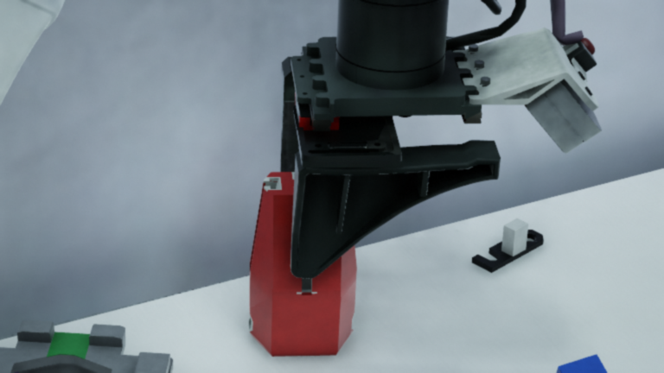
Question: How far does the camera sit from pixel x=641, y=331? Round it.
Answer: 1.04 metres

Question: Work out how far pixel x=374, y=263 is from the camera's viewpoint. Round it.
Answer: 1.10 metres

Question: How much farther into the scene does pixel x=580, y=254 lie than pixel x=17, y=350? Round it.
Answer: 0.15 metres

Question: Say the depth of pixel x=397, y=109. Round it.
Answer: 0.93 metres

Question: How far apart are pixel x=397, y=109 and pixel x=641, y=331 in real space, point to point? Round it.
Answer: 0.22 metres

